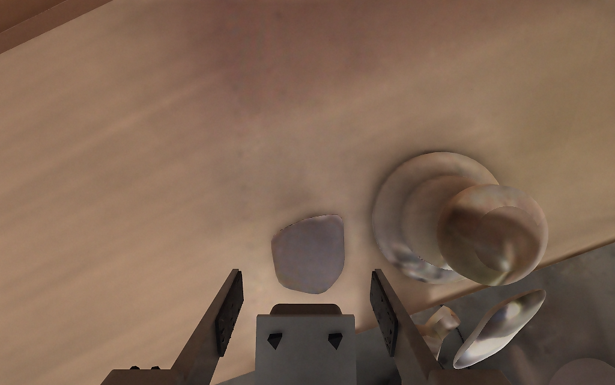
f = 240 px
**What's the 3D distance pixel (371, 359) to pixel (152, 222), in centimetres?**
The distance is about 88.5 cm.

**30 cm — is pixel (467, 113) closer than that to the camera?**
yep

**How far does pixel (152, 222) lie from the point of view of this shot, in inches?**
Maybe 9.0 in.

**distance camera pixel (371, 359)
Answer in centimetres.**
Approximately 82.9 cm.

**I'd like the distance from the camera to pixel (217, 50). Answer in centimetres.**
It's about 22.0 cm away.

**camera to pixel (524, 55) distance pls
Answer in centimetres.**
Close to 21.9 cm.

